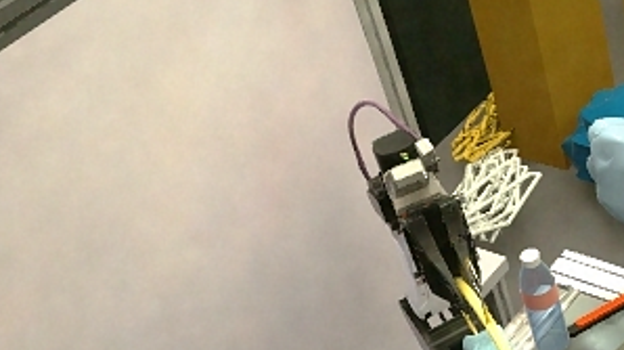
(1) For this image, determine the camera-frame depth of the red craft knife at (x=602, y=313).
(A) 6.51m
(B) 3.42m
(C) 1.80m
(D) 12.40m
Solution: C
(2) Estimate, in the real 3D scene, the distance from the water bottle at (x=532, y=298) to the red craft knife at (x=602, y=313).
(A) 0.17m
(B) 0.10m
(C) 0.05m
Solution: A
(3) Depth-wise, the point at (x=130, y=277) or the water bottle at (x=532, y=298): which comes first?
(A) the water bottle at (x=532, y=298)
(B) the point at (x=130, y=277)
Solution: B
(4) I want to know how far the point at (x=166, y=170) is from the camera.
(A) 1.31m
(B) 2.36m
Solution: A
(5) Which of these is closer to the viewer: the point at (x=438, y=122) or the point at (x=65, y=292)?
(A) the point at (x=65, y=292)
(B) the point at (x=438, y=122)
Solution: A
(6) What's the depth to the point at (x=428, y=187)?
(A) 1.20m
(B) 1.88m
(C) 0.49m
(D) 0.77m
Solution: A
